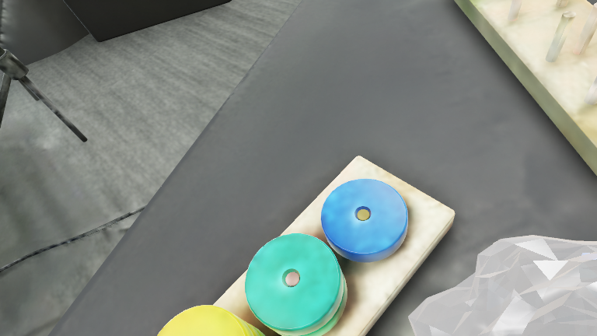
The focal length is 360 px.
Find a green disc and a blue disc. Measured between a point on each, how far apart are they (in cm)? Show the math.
Green disc: pixel (273, 292), depth ≈ 13.1 cm
Blue disc: pixel (337, 216), depth ≈ 15.4 cm
Difference across the image ≈ 3.6 cm
Depth difference = 15.4 − 13.1 = 2.3 cm
Distance = √(difference across the image² + depth difference²) = √(3.6² + 2.3²) = 4.3 cm
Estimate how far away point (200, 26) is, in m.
1.303
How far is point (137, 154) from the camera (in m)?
0.997
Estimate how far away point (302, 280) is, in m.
0.131
